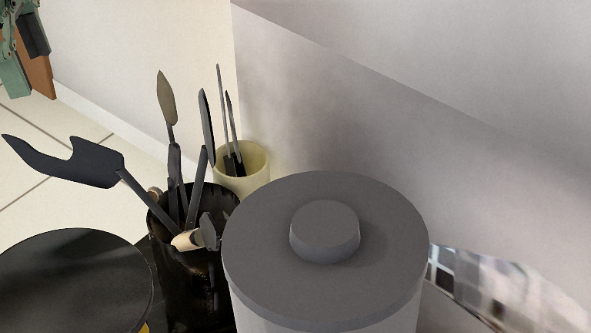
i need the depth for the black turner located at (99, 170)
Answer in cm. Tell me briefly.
It's about 110.1 cm away.
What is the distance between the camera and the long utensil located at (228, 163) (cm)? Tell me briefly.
It's roughly 120.7 cm from the lens.
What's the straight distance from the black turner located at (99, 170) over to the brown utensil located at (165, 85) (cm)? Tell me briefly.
They're about 11.2 cm apart.
